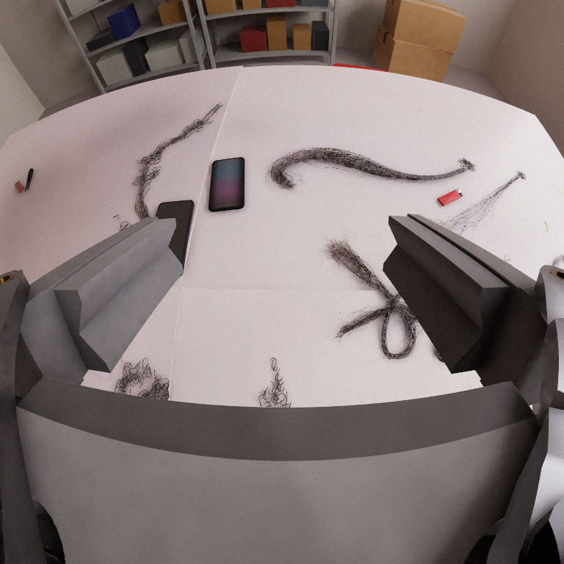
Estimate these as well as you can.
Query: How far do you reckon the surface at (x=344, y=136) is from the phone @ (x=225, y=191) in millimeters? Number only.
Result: 304
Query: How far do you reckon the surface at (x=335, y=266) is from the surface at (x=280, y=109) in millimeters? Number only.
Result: 448
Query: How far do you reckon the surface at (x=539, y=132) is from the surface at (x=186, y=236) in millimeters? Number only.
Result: 1232
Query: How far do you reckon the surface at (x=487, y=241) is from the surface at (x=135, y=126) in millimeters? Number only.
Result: 929
